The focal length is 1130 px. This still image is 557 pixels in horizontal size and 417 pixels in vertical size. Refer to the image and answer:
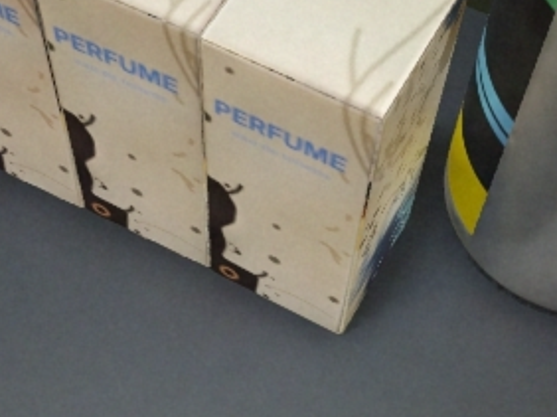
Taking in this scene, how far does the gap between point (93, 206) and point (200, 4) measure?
9.0cm

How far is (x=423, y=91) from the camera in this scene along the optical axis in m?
0.22

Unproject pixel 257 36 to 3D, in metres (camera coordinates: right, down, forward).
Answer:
(-0.004, -0.031, 0.207)

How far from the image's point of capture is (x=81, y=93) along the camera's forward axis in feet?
0.80

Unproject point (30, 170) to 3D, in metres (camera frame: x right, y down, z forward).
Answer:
(-0.063, -0.010, 0.287)

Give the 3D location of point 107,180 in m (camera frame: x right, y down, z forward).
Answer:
(-0.041, -0.007, 0.270)

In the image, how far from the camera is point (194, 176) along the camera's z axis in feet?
0.81

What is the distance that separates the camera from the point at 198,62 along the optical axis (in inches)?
8.40

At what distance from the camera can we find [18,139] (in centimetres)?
27.5

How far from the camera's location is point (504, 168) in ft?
0.82

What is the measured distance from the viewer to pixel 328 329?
27.4 cm

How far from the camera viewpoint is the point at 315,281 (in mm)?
258

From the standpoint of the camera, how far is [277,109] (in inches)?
8.32
